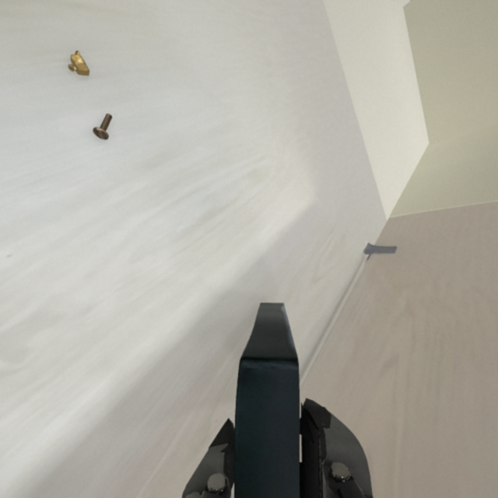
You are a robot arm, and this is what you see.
1. After going 60mm forward, am I still short of the metal screw? Return a boolean.
False
2. After going 30mm forward, am I still short of the brass fitting? Return a boolean.
False
3. You're trying to reach the metal screw. Move left or right?
Left
4. In this wrist-cam shot, is the brass fitting on the left or the right side of the fingers?
Left
